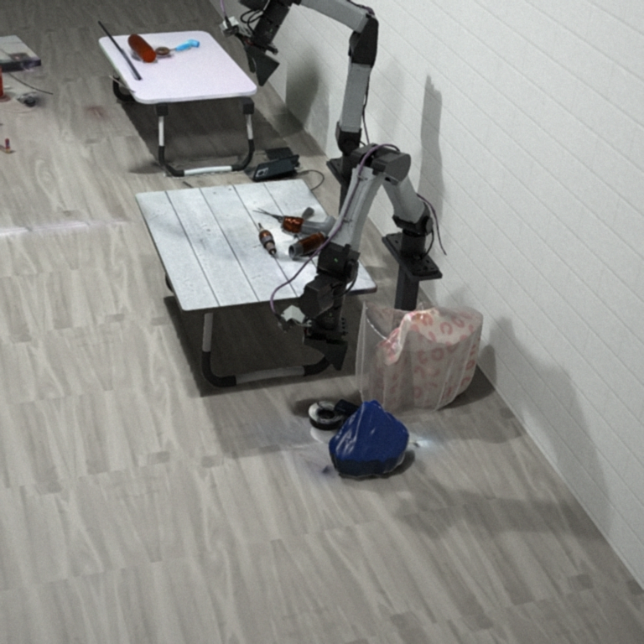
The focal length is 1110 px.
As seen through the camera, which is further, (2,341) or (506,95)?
(2,341)

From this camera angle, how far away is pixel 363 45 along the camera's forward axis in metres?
2.896

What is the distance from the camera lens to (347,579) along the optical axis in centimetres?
226.5

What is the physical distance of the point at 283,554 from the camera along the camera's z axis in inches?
91.05

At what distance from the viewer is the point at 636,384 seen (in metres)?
2.225

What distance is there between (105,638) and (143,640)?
73 millimetres

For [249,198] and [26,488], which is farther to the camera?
[249,198]

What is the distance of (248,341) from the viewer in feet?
9.716

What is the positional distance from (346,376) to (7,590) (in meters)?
1.033

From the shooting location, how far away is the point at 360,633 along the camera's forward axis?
7.051 ft

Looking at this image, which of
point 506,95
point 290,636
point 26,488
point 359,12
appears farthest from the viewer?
point 359,12

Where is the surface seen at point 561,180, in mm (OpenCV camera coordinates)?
(520, -307, 2412)

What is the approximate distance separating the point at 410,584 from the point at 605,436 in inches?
20.55

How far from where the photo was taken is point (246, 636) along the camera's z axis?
2.126 meters

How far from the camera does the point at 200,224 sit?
287.5 centimetres

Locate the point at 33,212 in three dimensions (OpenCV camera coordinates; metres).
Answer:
(-0.907, -0.343, 3.487)

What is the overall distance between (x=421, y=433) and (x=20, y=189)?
168.6 centimetres
